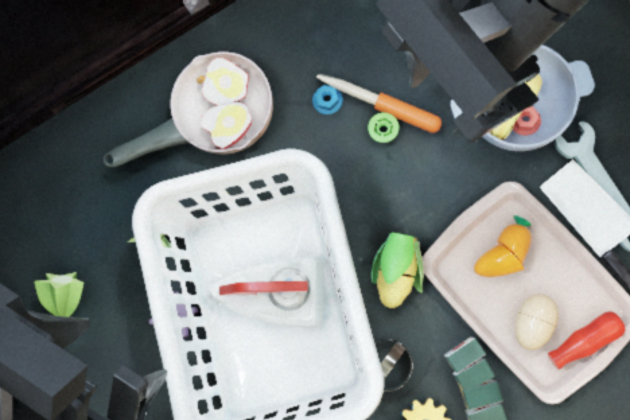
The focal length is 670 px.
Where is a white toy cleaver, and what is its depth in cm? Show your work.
Location: (587, 218)
Endpoints: (588, 242), (624, 211)
Size in pixels = √((624 − 588)² + (242 − 211)²) = 48 px
Physical size ≈ 5.1 cm
Depth = focal length × physical size ÷ size in pixels = 670 × 5.1 ÷ 48 = 71.2 cm
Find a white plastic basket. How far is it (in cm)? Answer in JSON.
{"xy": [268, 229], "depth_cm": 75.7}
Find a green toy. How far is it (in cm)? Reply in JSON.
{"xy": [391, 119], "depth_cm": 75.9}
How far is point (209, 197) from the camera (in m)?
0.77
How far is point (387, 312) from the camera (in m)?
0.74
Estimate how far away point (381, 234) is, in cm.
75.6
